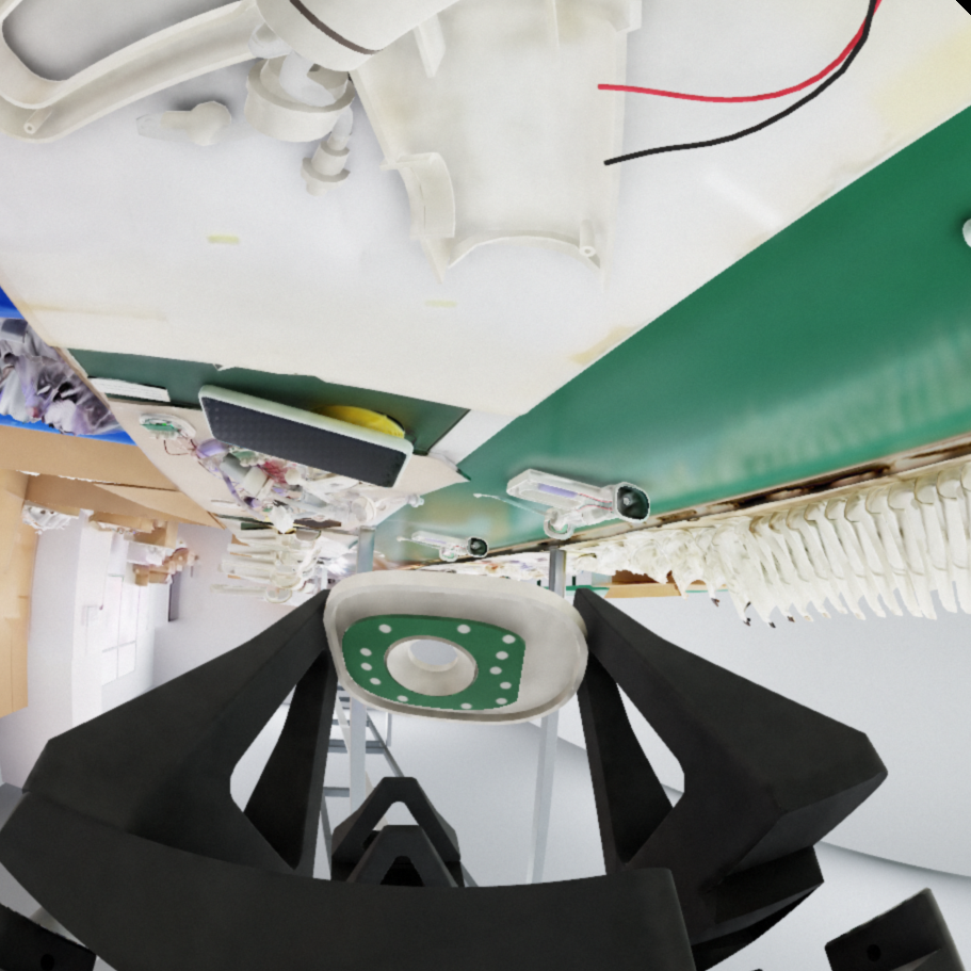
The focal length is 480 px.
In the tool frame, the up-or-down offset from the tool line to the white plastic housing at [537, 82] is 5 in up.
Relative to the gripper, the tablet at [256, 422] is on the left.
For the fingertips to be even with the tablet, the arm must advance 9 in.
The estimated depth of the white plastic housing at [537, 82] from the camera is 4 in.
With respect to the gripper tips, the lateral displacement of the white plastic housing at [537, 82] is 1 in right.
